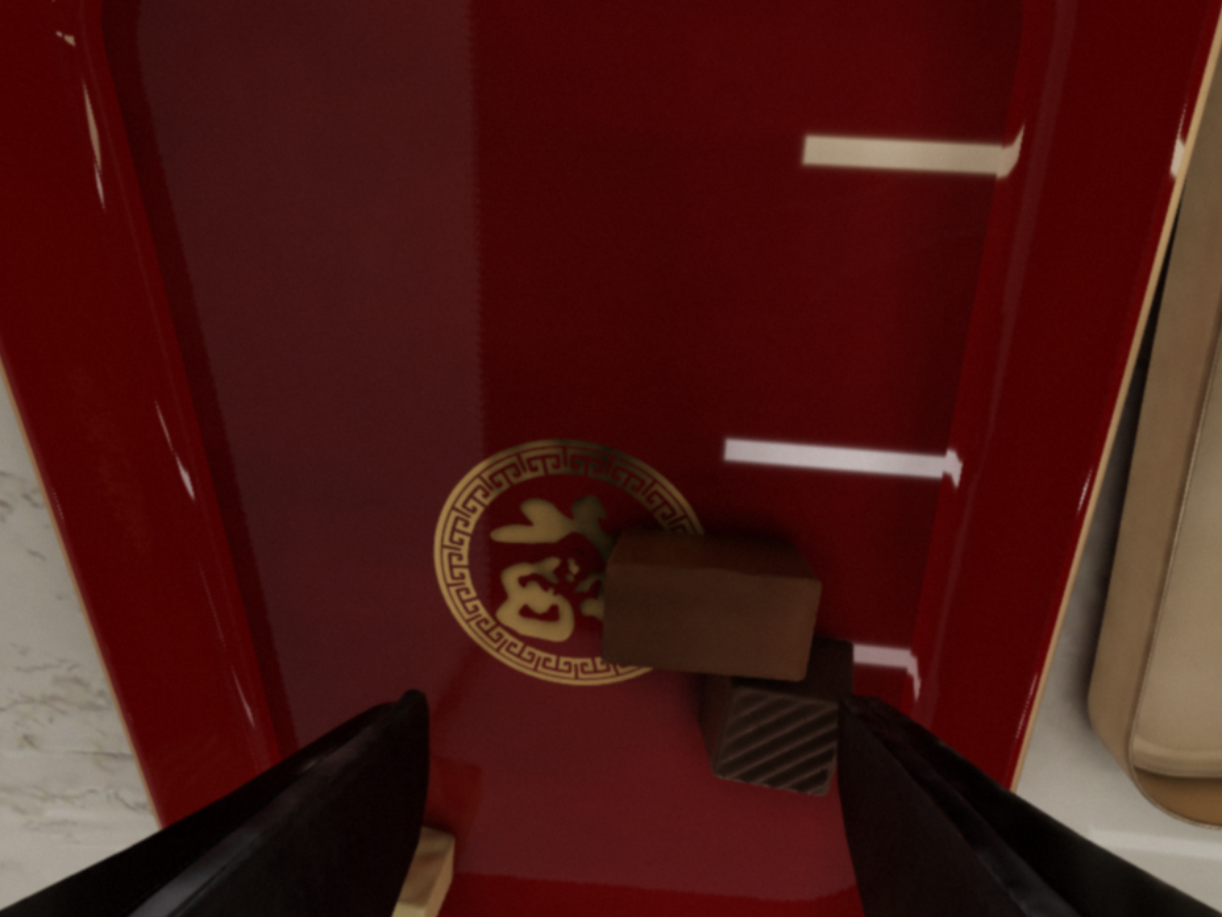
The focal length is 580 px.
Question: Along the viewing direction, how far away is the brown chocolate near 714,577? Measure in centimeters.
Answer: Maybe 9.8cm.

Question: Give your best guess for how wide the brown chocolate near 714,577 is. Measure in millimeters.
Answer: Something like 24mm.

